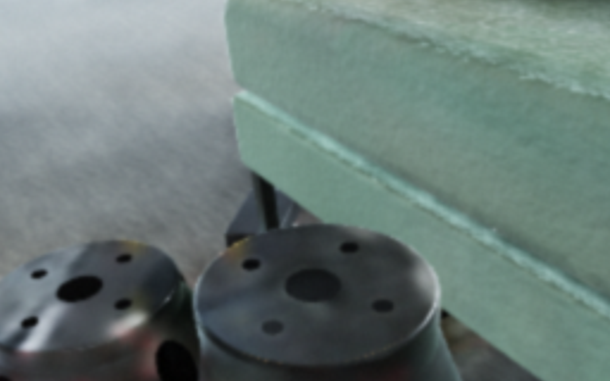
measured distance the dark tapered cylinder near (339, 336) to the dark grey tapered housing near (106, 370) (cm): 8.1
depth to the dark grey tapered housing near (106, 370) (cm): 19.0
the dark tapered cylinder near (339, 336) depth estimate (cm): 13.8
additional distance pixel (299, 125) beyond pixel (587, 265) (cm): 22.0
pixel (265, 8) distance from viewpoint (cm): 47.5
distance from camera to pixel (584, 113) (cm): 26.8
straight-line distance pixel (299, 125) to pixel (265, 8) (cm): 8.1
